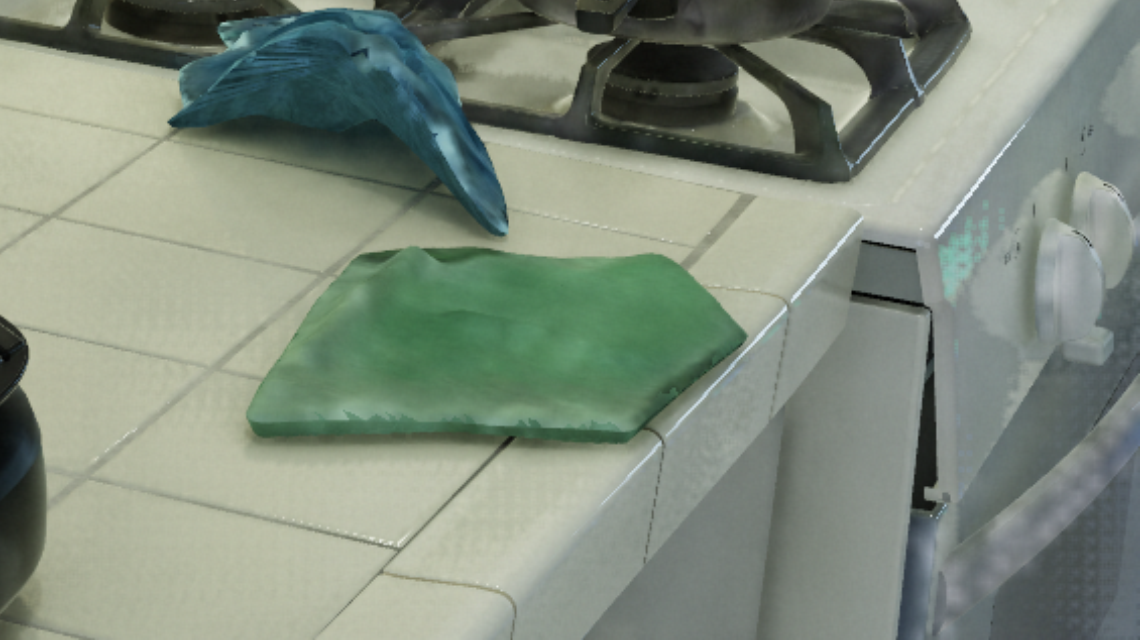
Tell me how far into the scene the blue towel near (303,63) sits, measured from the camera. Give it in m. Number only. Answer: 1.66
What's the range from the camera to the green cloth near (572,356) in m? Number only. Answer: 1.46
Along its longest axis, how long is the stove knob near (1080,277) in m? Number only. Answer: 0.05
